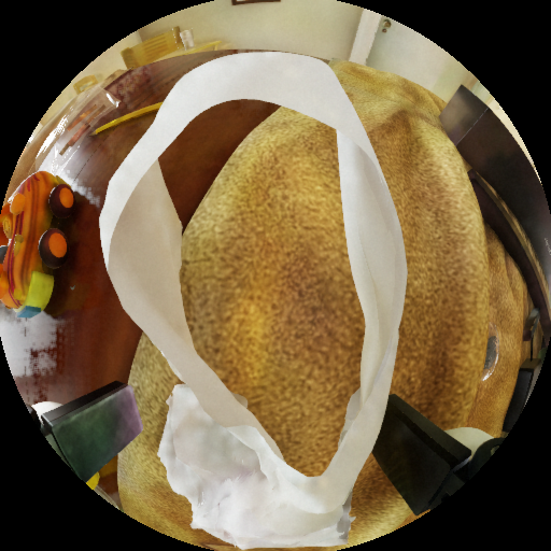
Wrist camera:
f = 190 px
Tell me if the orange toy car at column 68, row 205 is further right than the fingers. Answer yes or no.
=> no
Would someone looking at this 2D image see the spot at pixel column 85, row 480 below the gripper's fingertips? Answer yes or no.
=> yes
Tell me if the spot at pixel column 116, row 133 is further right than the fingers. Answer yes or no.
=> no
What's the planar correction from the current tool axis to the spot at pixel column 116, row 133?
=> 151 mm left / 198 mm up
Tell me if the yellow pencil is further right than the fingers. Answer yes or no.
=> no
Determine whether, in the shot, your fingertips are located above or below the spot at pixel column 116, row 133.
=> below
